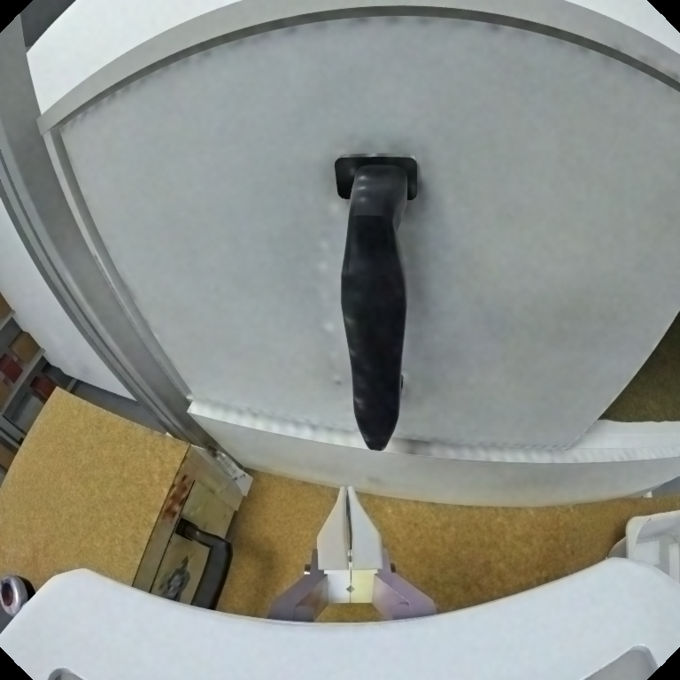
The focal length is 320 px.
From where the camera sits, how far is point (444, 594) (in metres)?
0.37

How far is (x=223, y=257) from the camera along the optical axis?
0.686 feet

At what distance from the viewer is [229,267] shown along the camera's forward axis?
21.5 cm

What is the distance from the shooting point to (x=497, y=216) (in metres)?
0.15

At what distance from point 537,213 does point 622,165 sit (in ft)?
0.20

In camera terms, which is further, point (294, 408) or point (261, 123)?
point (294, 408)

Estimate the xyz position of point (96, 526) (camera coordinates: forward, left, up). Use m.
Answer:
(0.284, 0.331, -0.253)

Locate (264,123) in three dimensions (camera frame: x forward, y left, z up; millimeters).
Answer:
(136, 40, 114)

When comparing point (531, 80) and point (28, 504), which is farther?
point (28, 504)

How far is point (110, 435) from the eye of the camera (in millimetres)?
386

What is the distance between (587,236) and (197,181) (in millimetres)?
237

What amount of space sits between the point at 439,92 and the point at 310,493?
0.59 meters

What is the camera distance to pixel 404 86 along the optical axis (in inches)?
4.34

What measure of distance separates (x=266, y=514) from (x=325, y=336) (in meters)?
0.43

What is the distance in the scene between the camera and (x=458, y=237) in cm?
16.1

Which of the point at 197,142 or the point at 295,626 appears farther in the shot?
the point at 197,142

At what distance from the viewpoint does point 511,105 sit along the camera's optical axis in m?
0.10

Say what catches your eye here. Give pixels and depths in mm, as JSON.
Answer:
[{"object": "sliding cabinet door", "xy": [279, 183], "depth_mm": 162}, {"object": "drawer", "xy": [205, 550], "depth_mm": 405}]
